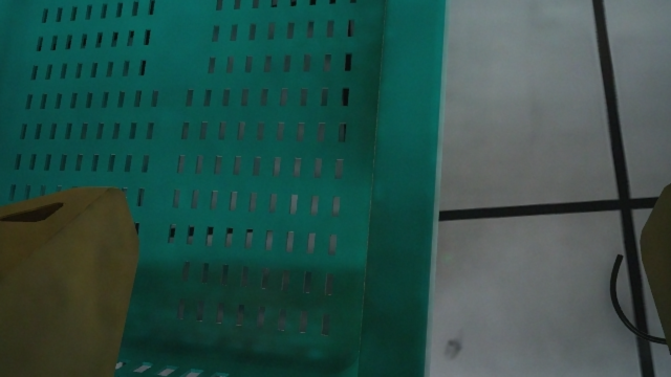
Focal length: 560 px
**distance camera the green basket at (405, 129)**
Depth: 11.1 cm.

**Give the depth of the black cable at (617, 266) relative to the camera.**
Somewhere near 19.1 cm.

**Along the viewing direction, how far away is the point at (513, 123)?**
The point at (513, 123) sits about 21.3 cm away.

